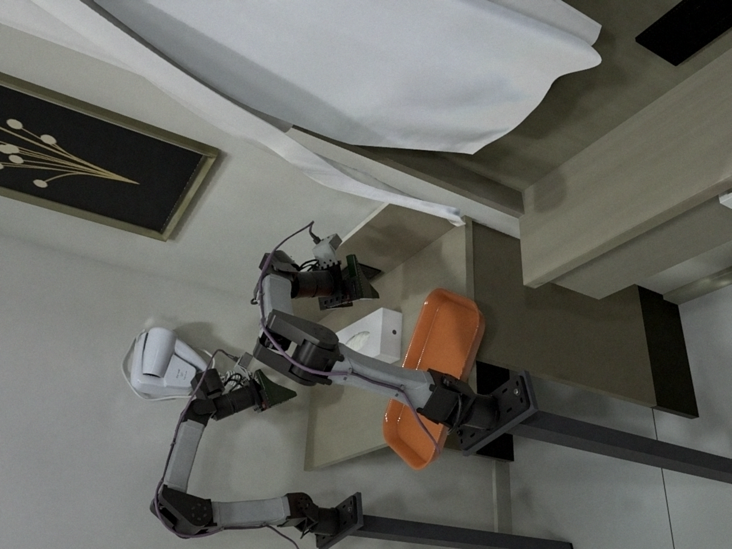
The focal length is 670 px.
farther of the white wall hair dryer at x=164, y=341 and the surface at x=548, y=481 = The surface at x=548, y=481
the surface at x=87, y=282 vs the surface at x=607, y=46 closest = The surface at x=607, y=46
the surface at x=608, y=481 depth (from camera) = 6.5 feet
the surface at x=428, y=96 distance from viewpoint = 3.5 feet
